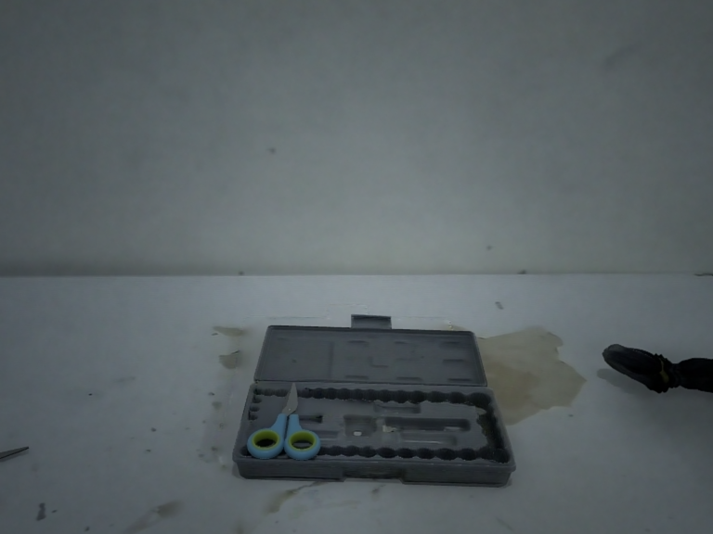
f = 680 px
Q1. how about the blue scissors seen at (293,421), is it farther than 1 m from the camera
A1. Nope

Q2. What depth does the camera see the grey case seen at (361,383) at?
A2. Around 0.700 m

Q3. When you look at this photo, can you tell me which of the two, the spot at (341,346) or the spot at (288,435), is positioned farther away from the camera that took it?
A3. The spot at (341,346)

Q4. Need to know how much deeper the spot at (379,349) is than the spot at (322,436).
A4. Around 0.168 m

Q5. So how far is the grey case seen at (361,383) from the blue scissors seen at (293,421)?
A5. Around 0.107 m

Q6. Tell me the distance between the spot at (341,346) and the spot at (462,380).
A6. Around 0.151 m

